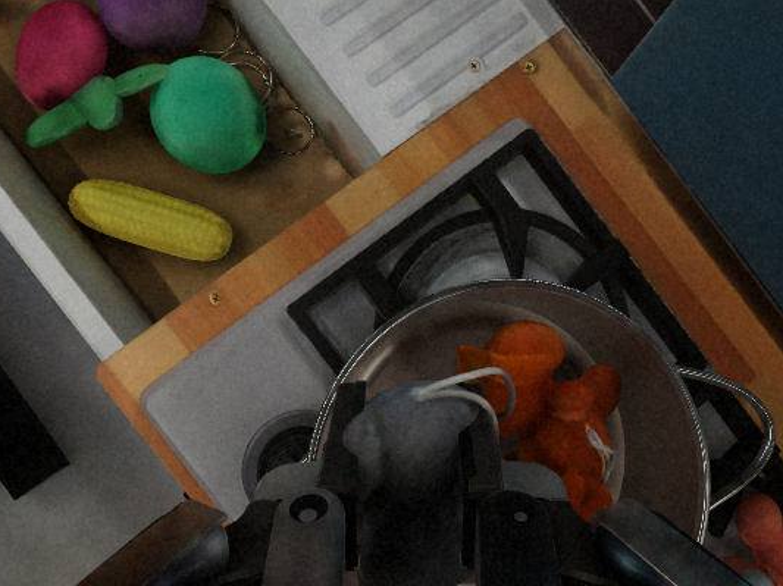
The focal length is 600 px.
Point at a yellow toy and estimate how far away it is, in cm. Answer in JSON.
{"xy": [110, 200], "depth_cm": 32.4}
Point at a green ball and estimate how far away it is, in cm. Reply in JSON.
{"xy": [184, 110], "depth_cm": 31.3}
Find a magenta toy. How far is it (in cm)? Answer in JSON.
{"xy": [59, 55], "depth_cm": 31.9}
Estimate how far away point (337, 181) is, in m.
0.384
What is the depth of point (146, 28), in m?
0.332
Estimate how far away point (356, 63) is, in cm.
28.7
